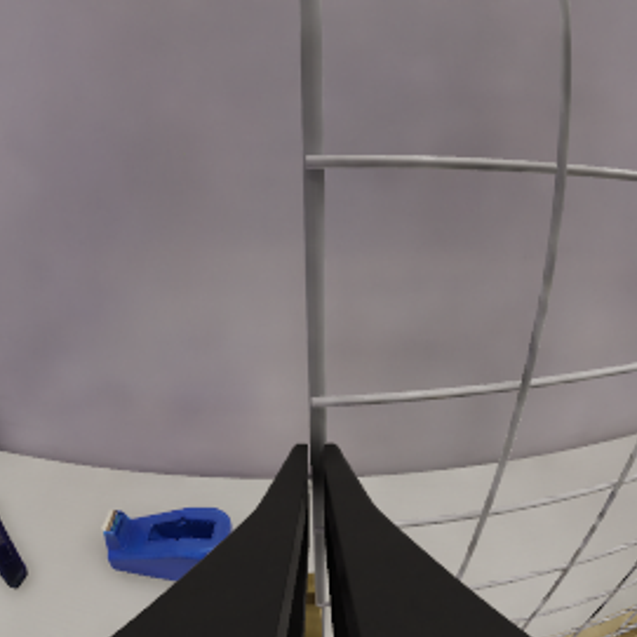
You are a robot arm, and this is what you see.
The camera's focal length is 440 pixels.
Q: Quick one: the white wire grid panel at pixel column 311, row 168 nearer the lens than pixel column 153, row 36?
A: Yes
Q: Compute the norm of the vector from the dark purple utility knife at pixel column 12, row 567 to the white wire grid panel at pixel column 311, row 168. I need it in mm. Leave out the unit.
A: 448
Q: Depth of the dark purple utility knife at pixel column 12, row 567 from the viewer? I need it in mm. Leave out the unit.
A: 296
